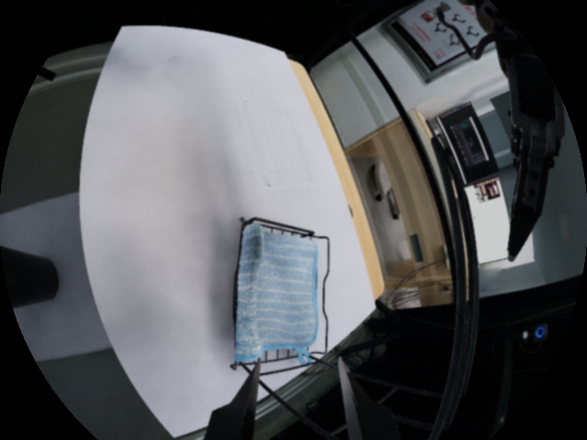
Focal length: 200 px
how far between the spot at 71,248 and the spot at 169,45
Measure in mm.
Answer:
approximately 588 mm
i need the depth for the black wire rack at pixel 461,271
Measure in mm.
Answer:
approximately 61 mm
The spot at 268,304 — depth? Measure in mm.
Answer:
approximately 232 mm
